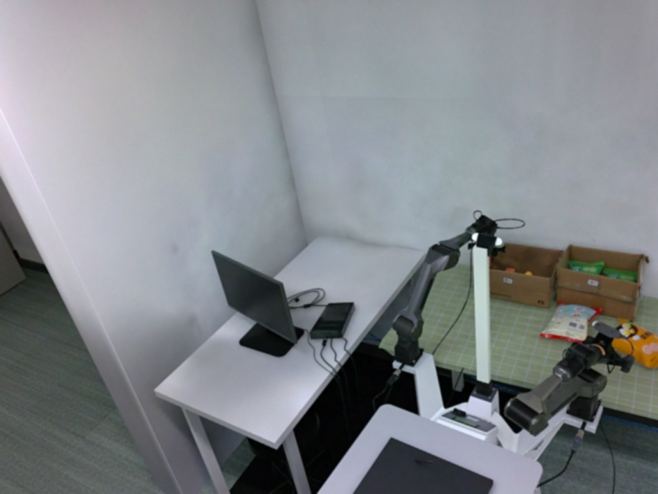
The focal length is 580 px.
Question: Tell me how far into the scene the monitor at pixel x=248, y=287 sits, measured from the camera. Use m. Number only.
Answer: 2.20

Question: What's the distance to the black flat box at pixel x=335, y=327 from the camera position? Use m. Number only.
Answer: 2.31

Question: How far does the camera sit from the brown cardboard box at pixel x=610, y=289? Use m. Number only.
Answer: 2.12

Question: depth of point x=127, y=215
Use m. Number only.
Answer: 2.10

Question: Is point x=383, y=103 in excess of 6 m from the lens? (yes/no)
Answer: no

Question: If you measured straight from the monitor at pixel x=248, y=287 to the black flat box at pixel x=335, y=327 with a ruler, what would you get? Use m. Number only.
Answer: 0.38

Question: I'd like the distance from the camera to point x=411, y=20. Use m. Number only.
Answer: 2.17

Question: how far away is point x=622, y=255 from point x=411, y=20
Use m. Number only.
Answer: 1.20

